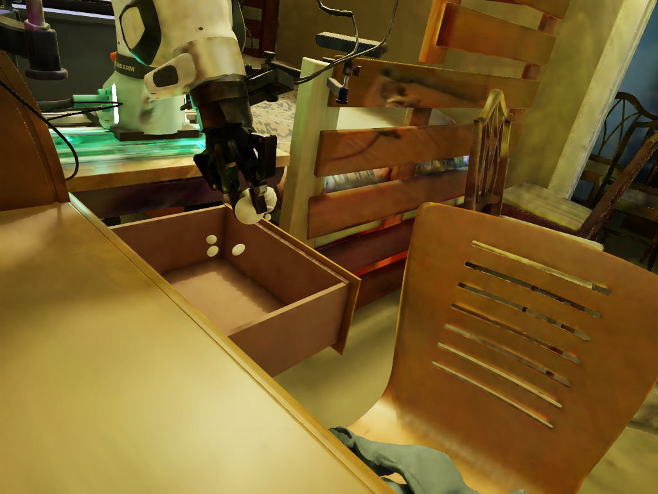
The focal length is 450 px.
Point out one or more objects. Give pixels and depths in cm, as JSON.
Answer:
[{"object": "wooden chair", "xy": [477, 428], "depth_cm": 82.3}, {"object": "dining chair", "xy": [500, 143], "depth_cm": 176.6}]

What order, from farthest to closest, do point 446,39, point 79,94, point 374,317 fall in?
point 374,317, point 446,39, point 79,94

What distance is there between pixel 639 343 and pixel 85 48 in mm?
1288

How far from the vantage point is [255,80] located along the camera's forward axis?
2.079 feet

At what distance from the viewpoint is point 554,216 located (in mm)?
2019

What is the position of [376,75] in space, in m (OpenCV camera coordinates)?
(0.143, -0.511, 1.350)

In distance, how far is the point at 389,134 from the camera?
1.531m

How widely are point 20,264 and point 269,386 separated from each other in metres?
0.325

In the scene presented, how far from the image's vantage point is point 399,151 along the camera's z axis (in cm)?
161.8

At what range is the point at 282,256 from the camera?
784 mm

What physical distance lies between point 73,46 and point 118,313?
910 millimetres

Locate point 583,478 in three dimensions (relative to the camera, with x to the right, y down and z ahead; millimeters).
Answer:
(407, 370, 724)

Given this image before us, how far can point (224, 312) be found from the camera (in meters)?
0.760

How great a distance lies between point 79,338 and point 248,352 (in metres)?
0.215

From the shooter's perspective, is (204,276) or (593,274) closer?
(593,274)

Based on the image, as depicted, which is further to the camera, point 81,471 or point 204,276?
point 204,276

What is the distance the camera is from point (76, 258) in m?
0.535

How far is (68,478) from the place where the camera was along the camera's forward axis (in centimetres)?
30.3
